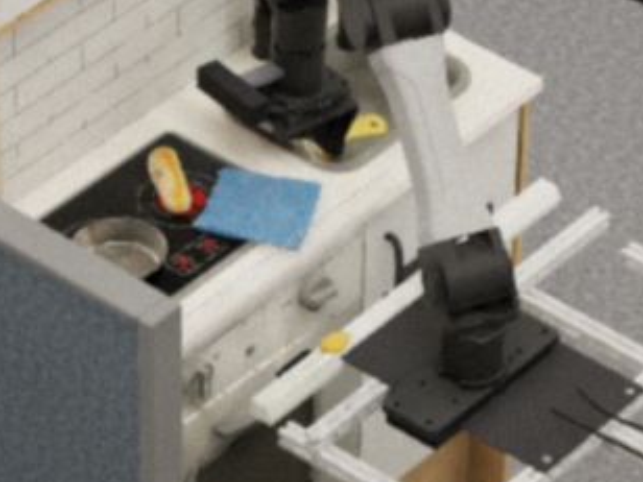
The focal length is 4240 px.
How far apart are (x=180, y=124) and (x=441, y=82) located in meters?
0.48

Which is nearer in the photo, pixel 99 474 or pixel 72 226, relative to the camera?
pixel 99 474

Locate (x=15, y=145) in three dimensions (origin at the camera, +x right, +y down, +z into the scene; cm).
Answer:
(-31.2, -9.8, 432.8)

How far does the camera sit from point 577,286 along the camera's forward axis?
5.28 m

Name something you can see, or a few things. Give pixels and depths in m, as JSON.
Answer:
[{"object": "knob", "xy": [312, 284], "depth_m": 4.347}, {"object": "bread roll", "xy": [168, 161], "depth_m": 4.376}, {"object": "blue cloth", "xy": [232, 215], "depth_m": 4.343}]

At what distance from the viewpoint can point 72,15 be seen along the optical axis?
430.8 centimetres

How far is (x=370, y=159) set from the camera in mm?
4431

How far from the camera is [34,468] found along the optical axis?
13.504 feet

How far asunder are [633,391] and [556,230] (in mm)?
1224

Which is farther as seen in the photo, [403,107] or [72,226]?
[72,226]

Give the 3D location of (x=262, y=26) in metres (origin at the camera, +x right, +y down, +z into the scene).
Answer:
(-0.064, -0.230, 4.538)

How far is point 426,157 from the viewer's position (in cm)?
406.2

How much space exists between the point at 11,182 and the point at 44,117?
7.5 centimetres

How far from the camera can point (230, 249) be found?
431.2 centimetres

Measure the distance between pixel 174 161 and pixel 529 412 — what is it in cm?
50.3

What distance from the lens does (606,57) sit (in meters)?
5.64

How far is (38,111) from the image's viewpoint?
4.33m

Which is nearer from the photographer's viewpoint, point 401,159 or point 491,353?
point 491,353
